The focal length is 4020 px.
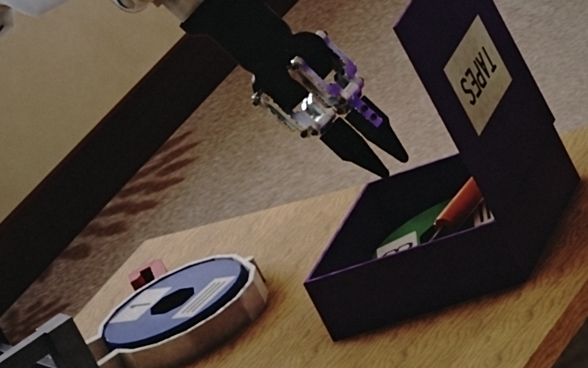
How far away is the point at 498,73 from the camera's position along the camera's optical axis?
3108 millimetres

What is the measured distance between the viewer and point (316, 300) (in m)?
3.111

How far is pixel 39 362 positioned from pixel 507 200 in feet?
1.573

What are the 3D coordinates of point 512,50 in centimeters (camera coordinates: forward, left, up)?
(314.2, -17.1, 10.4)

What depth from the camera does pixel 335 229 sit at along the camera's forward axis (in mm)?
3357

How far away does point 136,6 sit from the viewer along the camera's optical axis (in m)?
3.096

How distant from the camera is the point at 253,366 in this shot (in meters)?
3.159

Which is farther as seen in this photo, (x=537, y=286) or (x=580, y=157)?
(x=580, y=157)

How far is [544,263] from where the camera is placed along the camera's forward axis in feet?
10.048

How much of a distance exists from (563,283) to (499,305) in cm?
5.4

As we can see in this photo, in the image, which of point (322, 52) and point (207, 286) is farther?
point (207, 286)

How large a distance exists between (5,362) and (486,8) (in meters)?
0.645

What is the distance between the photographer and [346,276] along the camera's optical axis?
3.092m

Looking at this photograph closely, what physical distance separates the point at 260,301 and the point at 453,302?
245mm

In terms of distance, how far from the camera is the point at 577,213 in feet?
10.254

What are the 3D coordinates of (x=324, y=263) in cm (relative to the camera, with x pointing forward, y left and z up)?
(314.0, -2.4, -6.2)
